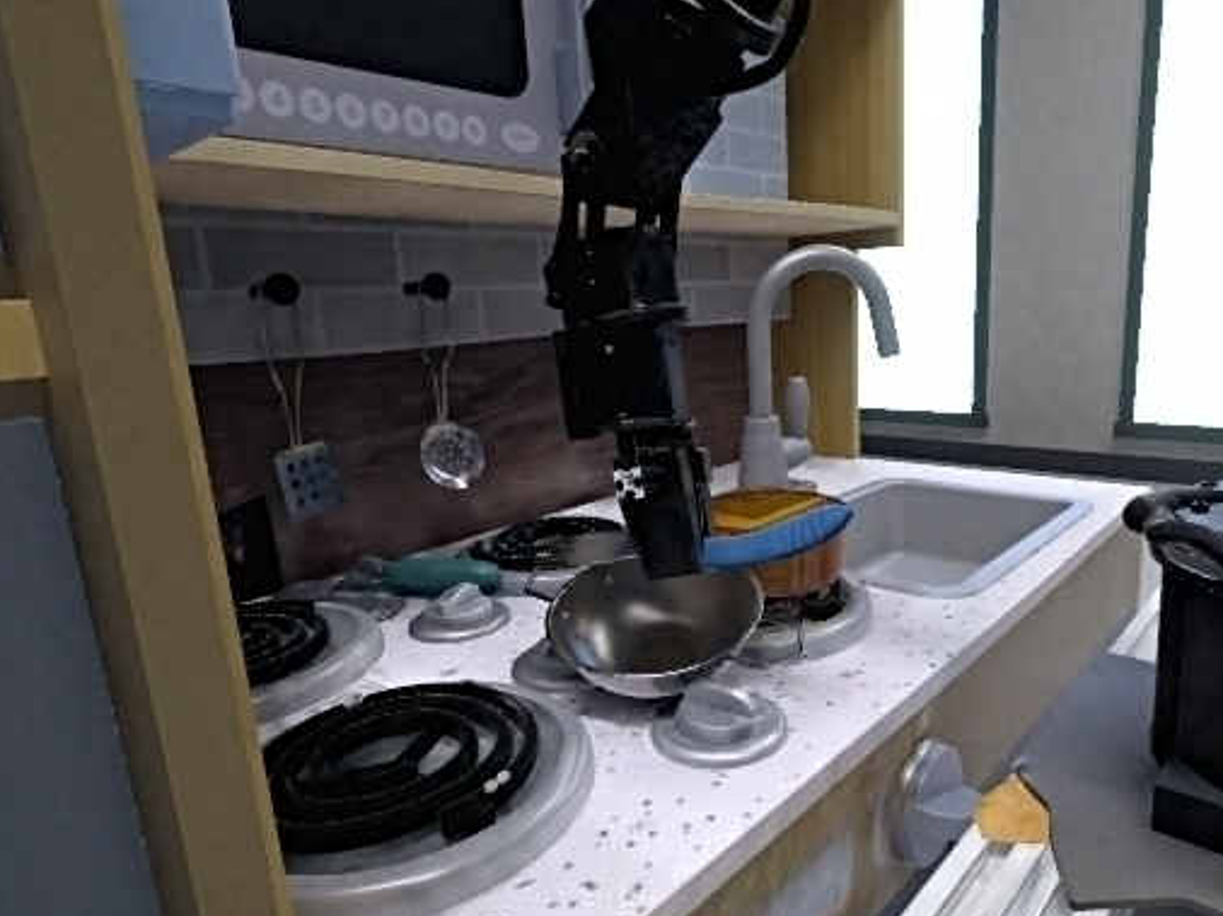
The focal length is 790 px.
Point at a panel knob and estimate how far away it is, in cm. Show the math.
Position in the image: (934, 791)
Opposite edges: (911, 862), (961, 761)
Apparent size = √((961 - 911)² + (862 - 761)²) = 113 px
True size ≈ 5.5 cm
Distance = focal length × true size / apparent size = 790 × 5.5 / 113 = 38.5 cm
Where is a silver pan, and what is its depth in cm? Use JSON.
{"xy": [634, 622], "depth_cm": 38.7}
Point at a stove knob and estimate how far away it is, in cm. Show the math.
Position in the image: (745, 711)
Opposite edges: (676, 709), (768, 709)
Apparent size = 768 - 676 = 92 px
True size ≈ 3.6 cm
Distance = focal length × true size / apparent size = 790 × 3.6 / 92 = 30.9 cm
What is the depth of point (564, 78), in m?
0.438
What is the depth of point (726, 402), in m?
0.828
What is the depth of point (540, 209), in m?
0.496
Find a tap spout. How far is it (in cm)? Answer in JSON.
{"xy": [791, 262], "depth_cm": 62.3}
